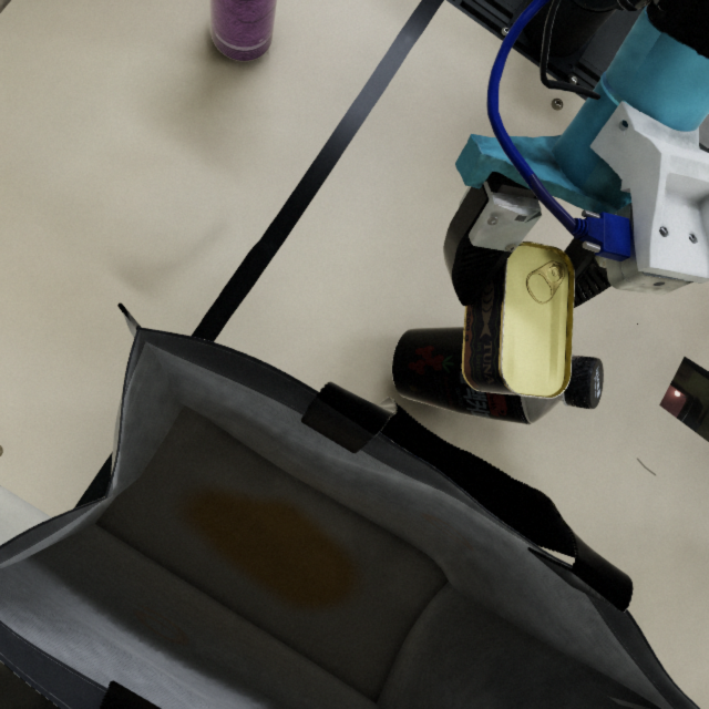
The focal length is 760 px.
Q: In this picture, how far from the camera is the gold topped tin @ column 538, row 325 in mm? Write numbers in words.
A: Four hundred ninety-seven millimetres.
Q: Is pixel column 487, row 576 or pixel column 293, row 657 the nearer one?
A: Pixel column 487, row 576.
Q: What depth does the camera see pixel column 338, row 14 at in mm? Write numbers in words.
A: Seven hundred twenty-six millimetres.
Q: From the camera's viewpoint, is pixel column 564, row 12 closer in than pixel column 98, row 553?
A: No.
